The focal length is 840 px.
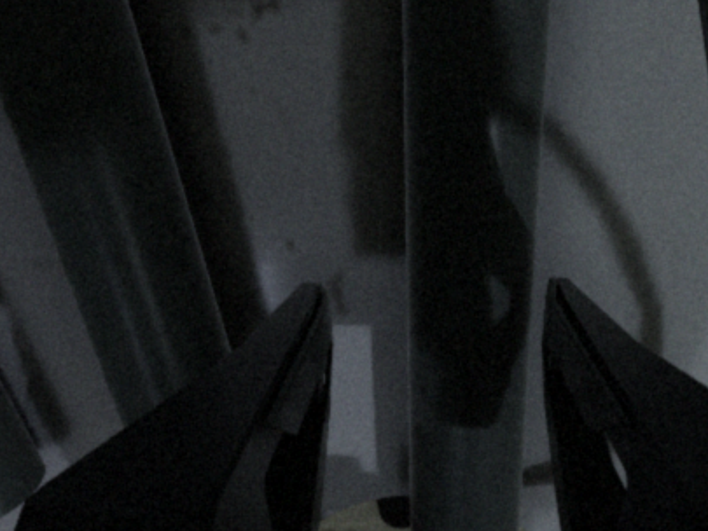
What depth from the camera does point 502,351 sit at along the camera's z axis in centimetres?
16.6

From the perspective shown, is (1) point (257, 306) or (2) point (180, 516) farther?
(1) point (257, 306)

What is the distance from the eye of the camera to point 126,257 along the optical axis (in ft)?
0.527

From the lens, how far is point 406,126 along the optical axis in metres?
0.156

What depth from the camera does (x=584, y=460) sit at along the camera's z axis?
142mm

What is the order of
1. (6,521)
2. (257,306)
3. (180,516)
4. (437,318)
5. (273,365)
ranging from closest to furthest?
(180,516)
(273,365)
(437,318)
(257,306)
(6,521)

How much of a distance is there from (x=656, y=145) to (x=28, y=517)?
13.6 cm

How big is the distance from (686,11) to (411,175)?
63mm

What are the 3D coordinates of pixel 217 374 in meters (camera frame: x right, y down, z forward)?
(-0.019, 0.015, 0.120)

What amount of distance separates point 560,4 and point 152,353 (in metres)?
0.105

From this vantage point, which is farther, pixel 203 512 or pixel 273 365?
pixel 273 365

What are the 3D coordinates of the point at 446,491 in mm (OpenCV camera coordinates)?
(20, 50, 182)

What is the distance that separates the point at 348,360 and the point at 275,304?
0.073ft

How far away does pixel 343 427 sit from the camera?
209 millimetres

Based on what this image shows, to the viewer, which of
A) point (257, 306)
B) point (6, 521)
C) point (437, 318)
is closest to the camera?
point (437, 318)

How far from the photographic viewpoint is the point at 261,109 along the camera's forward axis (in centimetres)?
17.6

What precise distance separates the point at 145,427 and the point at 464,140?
0.243 ft

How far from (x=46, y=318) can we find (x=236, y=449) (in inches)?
4.68

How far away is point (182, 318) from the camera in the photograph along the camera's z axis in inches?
6.68

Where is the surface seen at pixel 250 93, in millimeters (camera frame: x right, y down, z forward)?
(-21, -35, 174)

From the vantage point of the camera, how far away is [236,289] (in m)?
0.194

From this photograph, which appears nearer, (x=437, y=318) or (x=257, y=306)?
(x=437, y=318)

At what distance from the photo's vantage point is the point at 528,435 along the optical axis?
0.672 feet
